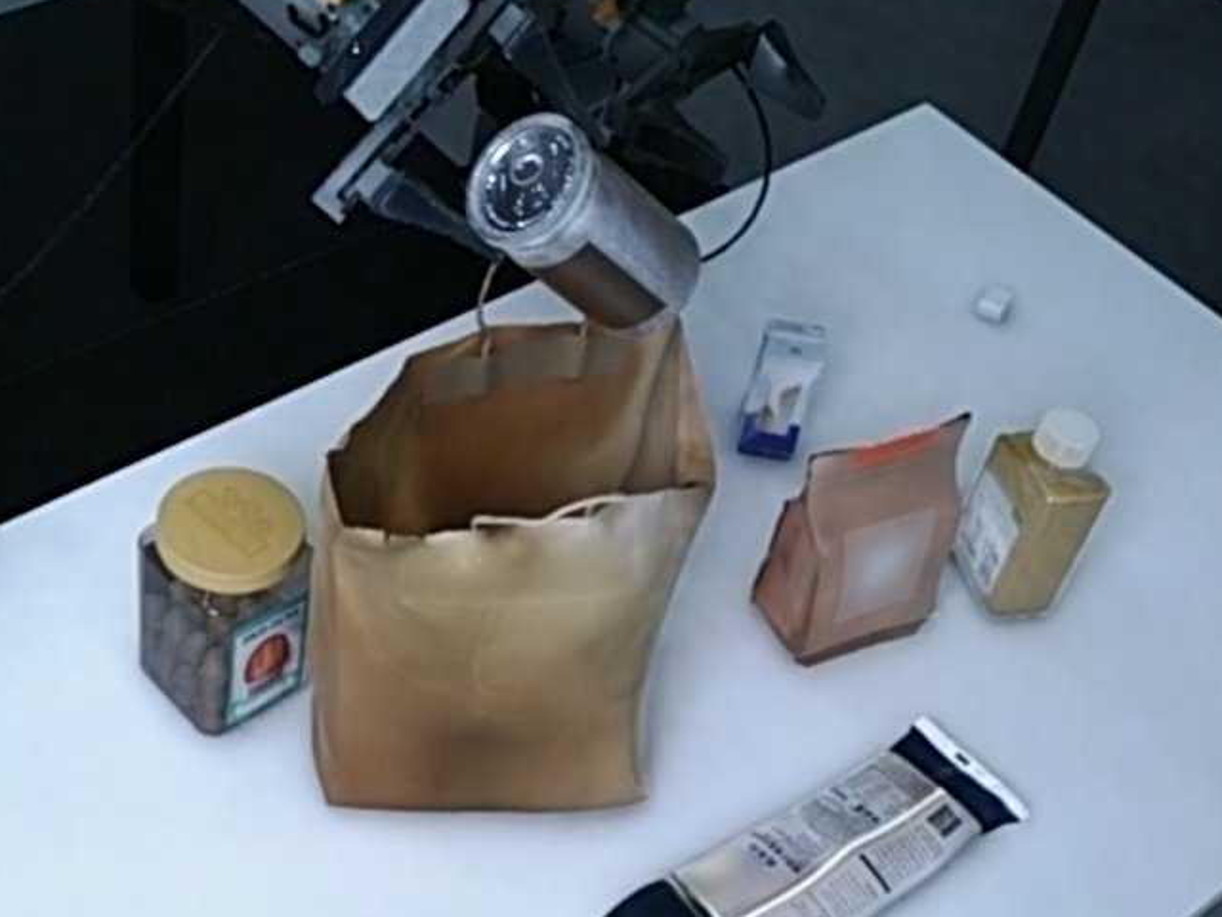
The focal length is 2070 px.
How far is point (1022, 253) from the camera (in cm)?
178.6
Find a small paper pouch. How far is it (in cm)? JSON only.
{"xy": [848, 587], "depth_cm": 140.5}
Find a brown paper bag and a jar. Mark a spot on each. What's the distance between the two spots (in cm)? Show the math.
Brown paper bag: pixel (432, 553), depth ≈ 114.1 cm
Jar: pixel (207, 652), depth ≈ 127.8 cm
Offset in the image plane ≈ 15.1 cm
Depth offset = 127.8 - 114.1 = 13.7 cm
Total distance = √(offset in the image plane² + depth offset²) = √(15.1² + 13.7²) = 20.4 cm
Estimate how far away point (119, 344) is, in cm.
162.4
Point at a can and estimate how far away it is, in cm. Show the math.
Pixel: (598, 234)
Edge pixels: (487, 146), (682, 309)
Apparent span = √((682 - 487)² + (309 - 146)²) = 254 px
Physical span ≈ 13.7 cm
Distance from the camera = focal length · physical span / apparent span = 2070 · 13.7 / 254 = 111.6 cm
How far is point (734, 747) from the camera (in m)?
1.39
